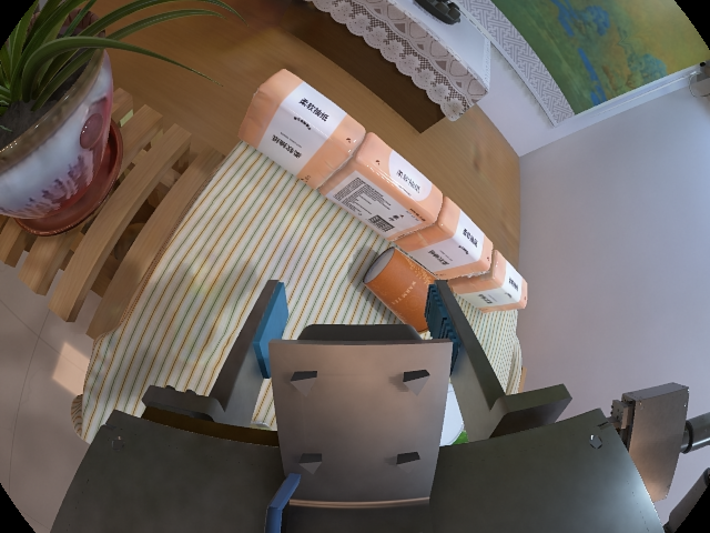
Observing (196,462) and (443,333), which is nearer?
(196,462)

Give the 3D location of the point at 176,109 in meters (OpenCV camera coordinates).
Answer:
(-0.421, -0.371, 0.515)

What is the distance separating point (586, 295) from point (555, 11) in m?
1.292

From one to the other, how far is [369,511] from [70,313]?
1.011 ft

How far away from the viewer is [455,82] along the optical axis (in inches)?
28.71

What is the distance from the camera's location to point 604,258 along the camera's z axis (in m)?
0.829

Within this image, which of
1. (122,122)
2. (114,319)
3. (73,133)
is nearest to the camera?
(73,133)

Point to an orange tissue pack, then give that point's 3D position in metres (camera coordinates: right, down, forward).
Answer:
[371, 182], at (0.016, -0.084, 0.278)

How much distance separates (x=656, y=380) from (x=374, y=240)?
0.973m

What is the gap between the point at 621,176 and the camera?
857 millimetres

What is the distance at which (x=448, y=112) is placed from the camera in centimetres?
83.1

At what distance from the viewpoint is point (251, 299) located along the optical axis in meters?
0.262

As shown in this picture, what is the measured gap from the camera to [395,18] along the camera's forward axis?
0.604 metres

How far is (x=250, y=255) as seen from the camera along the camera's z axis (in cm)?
26.9

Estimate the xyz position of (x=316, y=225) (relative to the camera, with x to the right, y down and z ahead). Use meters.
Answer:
(-0.043, -0.045, 0.316)

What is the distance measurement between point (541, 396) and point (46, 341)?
3.926ft

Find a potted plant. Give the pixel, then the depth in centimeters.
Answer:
(72, 116), 10.1 centimeters

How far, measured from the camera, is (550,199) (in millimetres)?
1200
